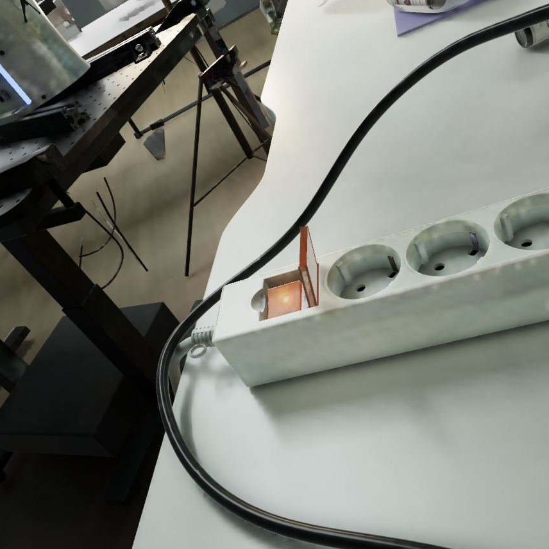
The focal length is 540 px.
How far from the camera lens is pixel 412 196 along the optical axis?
14.74 inches

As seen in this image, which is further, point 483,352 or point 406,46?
point 406,46

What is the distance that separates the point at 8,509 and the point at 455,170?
1502 mm

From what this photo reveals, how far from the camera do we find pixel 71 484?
1.389 m

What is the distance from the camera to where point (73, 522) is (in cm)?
129.6

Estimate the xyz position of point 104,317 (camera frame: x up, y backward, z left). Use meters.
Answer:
(-0.098, -1.218, 0.385)

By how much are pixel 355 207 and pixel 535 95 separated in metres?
0.155

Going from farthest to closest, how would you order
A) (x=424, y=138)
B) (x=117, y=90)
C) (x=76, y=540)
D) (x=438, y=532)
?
(x=76, y=540) > (x=117, y=90) > (x=424, y=138) > (x=438, y=532)

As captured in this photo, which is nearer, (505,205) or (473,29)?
(505,205)

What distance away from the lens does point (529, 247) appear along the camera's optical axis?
0.863ft

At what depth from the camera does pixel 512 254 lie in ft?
0.791

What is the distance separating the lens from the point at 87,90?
0.882 meters

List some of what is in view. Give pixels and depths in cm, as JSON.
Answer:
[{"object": "white power strip", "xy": [374, 292], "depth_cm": 28.6}]

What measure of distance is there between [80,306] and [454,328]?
3.395ft

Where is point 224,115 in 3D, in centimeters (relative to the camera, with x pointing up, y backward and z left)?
(49.6, -165.9, 15.5)

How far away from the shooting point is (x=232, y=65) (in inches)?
39.37

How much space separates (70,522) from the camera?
51.20 inches

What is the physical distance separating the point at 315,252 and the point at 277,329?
0.113m
